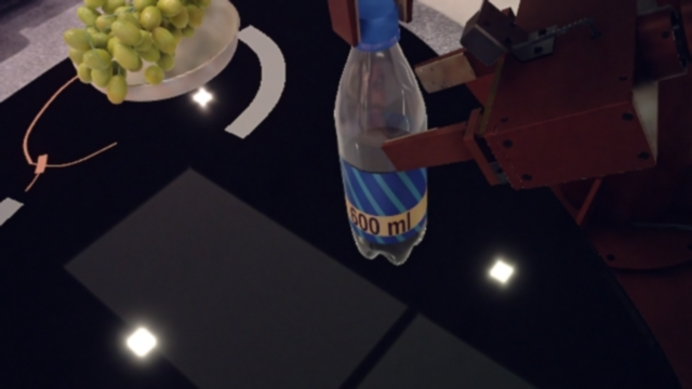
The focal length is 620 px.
How far back from the lens is point (433, 2)? I need it in centimetres.
Answer:
148.8
How far back from the lens is point (561, 144)? I need it in centimetres.
Answer:
31.2
How far back from the lens is point (414, 223)? I need it in centimetres.
Answer:
47.9
How far back from the lens is point (690, 202)? I need it in centimetres.
Answer:
68.1
How far back from the lens is point (170, 7)? I need it in centimetres.
Answer:
65.5
